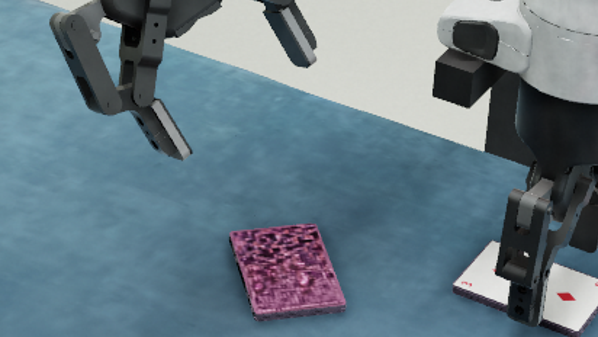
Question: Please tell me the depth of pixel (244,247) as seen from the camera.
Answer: about 127.5 centimeters

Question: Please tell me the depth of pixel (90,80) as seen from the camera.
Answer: about 104.3 centimeters

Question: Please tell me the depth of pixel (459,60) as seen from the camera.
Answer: about 114.7 centimeters

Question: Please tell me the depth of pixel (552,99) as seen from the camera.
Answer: about 112.5 centimeters

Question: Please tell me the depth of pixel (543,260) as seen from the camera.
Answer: about 116.7 centimeters

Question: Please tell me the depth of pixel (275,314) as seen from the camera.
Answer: about 122.0 centimeters

